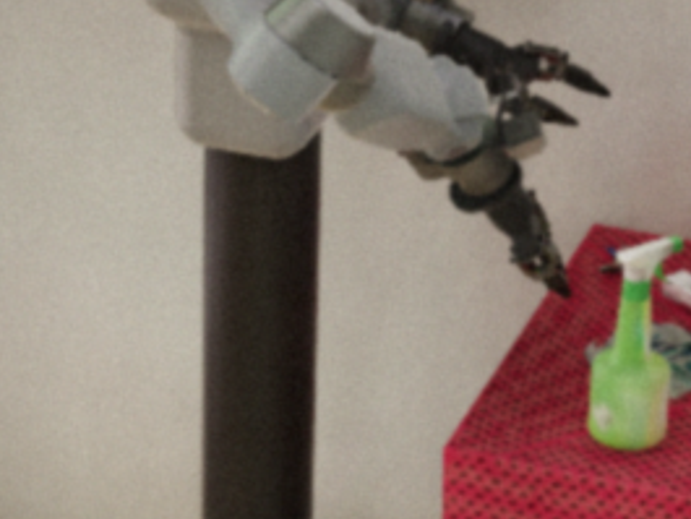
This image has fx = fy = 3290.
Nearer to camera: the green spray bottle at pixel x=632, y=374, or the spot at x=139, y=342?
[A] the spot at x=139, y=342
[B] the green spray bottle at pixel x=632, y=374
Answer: B
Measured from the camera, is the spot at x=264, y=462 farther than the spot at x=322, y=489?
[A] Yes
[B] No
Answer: B
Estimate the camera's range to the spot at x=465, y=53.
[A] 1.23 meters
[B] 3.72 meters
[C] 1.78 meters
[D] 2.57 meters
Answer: B
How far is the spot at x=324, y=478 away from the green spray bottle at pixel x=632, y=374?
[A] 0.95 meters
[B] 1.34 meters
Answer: A
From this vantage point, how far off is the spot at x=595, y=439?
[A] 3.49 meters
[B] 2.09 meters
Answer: A
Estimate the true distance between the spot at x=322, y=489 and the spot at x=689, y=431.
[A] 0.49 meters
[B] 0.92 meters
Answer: B
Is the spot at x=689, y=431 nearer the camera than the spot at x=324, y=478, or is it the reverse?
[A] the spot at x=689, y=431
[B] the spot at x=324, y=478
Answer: A
